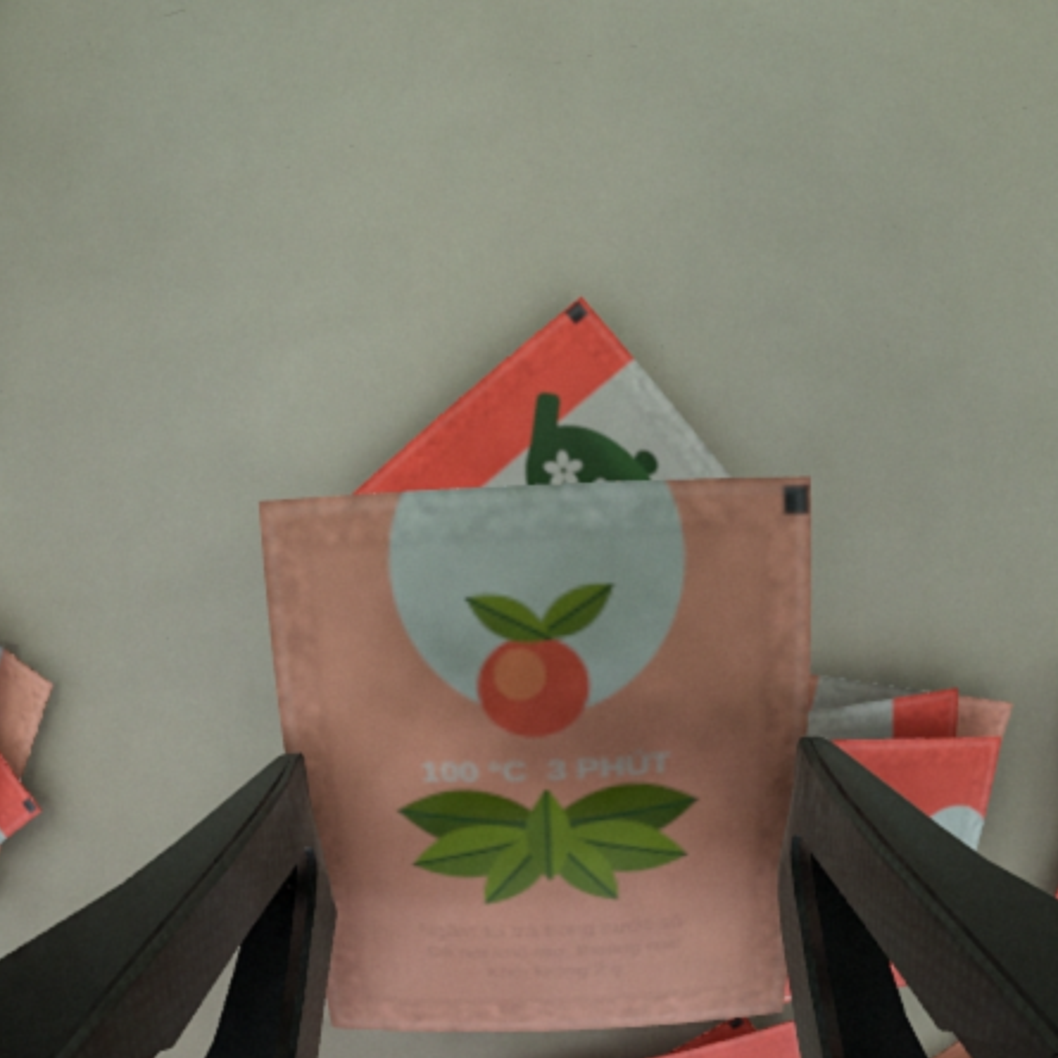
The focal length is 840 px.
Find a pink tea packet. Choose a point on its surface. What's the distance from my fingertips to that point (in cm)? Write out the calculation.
Where the fingertips would meet: pixel (547, 794), depth ≈ 10.1 cm
Pink tea packet: pixel (552, 707), depth ≈ 9.6 cm
Forward = object depth - fingertip depth = 9.6 - 10.1 = -0.5 cm
Right of the fingertips ≈ 0.1 cm
Down from the fingertips ≈ -1.2 cm
Total distance = sqrt(forward^2 + right^2 + down^2) = sqrt((-0.5)^2 + 0.1^2 + (-1.2)^2) = 1.3 cm
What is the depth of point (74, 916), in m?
0.061
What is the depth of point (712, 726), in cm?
9.7
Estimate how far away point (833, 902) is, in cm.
8.9
